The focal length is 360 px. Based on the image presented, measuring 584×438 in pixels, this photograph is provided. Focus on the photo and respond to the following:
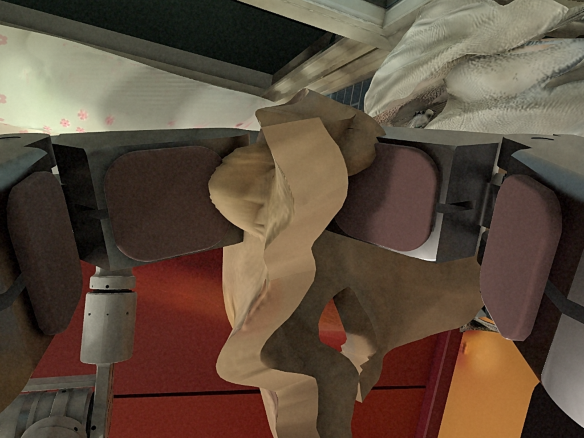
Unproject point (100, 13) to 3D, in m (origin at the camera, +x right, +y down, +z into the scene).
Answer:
(-0.819, -0.878, 1.548)

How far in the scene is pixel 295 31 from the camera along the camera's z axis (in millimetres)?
1816

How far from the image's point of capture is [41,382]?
665mm

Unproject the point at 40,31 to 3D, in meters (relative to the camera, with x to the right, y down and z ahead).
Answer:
(-0.830, -0.618, 1.195)

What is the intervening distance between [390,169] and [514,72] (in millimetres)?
290

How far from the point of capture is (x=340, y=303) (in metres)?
0.165

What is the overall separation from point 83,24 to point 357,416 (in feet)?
5.593

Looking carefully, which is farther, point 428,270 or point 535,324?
point 428,270

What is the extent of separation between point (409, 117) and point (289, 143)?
35.6cm

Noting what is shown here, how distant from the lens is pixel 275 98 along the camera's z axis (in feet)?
4.205

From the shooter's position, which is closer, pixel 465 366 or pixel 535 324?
pixel 535 324

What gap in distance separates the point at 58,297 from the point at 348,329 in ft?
0.394

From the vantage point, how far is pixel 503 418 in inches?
46.63

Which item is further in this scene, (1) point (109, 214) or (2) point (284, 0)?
(2) point (284, 0)

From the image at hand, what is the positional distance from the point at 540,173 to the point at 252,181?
0.064m

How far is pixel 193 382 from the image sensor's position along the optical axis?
3.701 ft

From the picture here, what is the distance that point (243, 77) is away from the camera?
4.753 feet

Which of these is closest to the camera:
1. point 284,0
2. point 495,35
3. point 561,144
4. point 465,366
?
point 561,144

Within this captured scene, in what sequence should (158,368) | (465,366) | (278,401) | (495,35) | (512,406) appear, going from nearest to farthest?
(278,401) < (495,35) < (158,368) < (512,406) < (465,366)

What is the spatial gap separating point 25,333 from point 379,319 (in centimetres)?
15.2

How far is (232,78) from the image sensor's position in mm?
1436

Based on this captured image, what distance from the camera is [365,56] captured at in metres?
0.626

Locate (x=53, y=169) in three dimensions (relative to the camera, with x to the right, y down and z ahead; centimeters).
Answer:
(-28.3, -5.9, 42.9)
